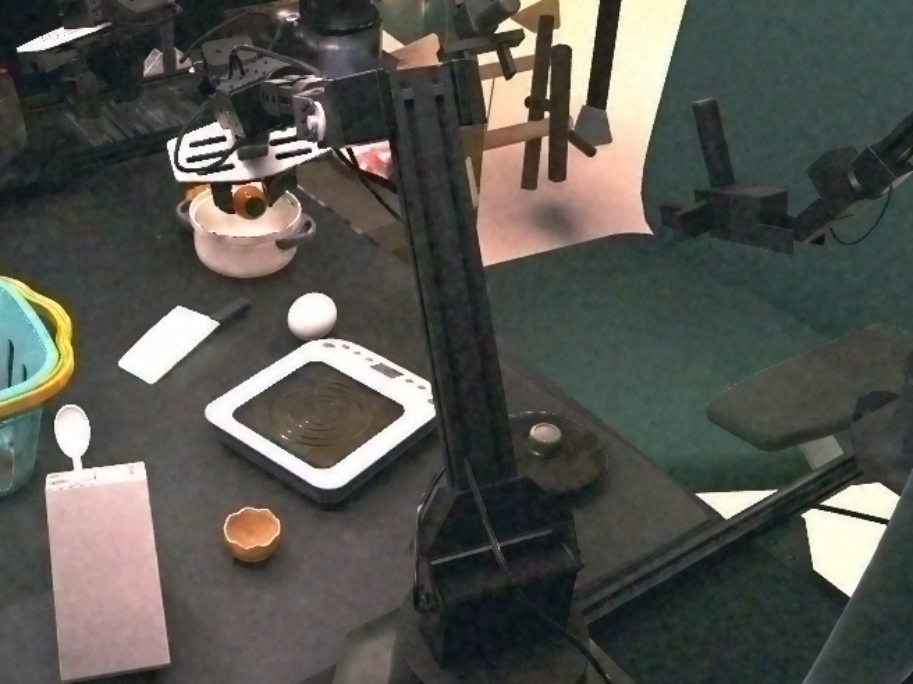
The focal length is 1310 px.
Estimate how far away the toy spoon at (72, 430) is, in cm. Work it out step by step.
True size: about 4.9 cm
Endpoints: (67, 404), (80, 469)
Apparent size = sqrt((80 - 67)^2 + (469 - 404)^2) = 66 px
Distance = focal length * true size / apparent size = 1310 * 4.9 / 66 = 97.3 cm
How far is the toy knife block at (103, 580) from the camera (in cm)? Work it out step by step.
True size: about 14.4 cm
Endpoints: (89, 468), (116, 675)
Apparent size = sqrt((116 - 89)^2 + (675 - 468)^2) = 209 px
Distance = focal length * true size / apparent size = 1310 * 14.4 / 209 = 90.3 cm
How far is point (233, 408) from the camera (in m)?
1.138
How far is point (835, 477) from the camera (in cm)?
111.1
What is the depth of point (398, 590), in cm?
101.3
